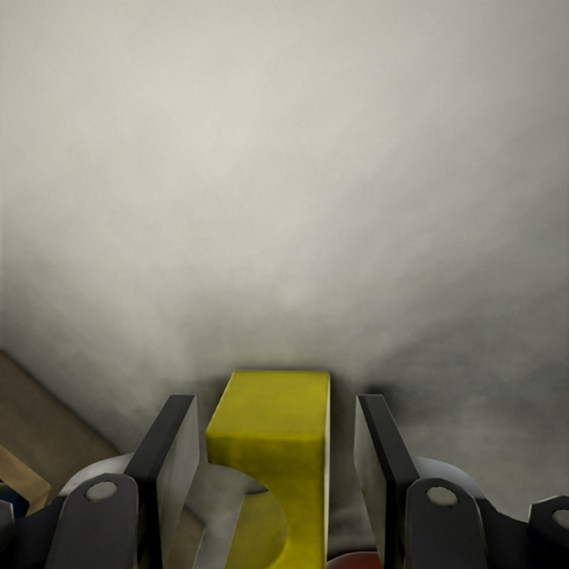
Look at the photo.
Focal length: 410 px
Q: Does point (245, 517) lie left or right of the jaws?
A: Left.
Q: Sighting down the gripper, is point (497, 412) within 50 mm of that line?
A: No.
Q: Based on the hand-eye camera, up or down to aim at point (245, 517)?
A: Down.
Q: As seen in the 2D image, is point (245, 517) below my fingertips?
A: Yes.
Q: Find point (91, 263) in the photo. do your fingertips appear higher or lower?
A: Lower.
